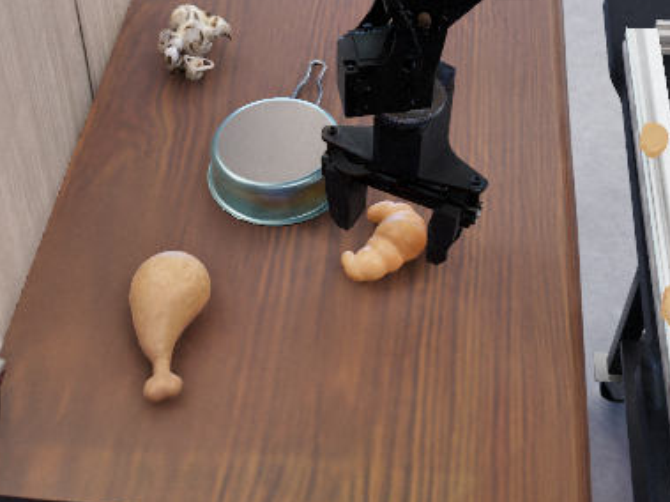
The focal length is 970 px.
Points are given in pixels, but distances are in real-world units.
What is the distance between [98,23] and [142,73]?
4.8 centimetres

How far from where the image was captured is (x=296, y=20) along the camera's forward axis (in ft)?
2.55

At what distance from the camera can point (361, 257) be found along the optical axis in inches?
23.45

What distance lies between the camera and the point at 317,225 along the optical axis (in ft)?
2.10

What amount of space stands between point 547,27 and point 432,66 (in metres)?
0.31

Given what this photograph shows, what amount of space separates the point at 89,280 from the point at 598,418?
2.993ft

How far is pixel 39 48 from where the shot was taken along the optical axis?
2.049 feet

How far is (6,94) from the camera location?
57.8 centimetres

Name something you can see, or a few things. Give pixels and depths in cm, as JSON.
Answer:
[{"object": "brown toy chicken drumstick", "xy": [170, 287], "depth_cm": 56.5}, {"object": "spotted white toy", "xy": [181, 46], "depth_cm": 71.5}, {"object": "silver metal pot", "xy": [280, 181], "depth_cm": 62.2}, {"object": "croissant", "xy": [377, 255], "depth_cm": 59.4}]

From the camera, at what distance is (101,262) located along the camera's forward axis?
626 mm

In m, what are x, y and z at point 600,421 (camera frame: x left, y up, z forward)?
(-0.360, -0.232, 1.336)

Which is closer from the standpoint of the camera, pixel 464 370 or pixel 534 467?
pixel 534 467

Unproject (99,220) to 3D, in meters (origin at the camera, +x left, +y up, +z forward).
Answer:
(0.158, 0.021, 0.650)

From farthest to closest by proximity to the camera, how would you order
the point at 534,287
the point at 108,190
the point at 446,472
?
the point at 108,190, the point at 534,287, the point at 446,472

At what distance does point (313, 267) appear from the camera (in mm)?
616

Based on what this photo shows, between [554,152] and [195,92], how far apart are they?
0.26 metres

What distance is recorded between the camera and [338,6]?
785mm

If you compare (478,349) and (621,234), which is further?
(621,234)
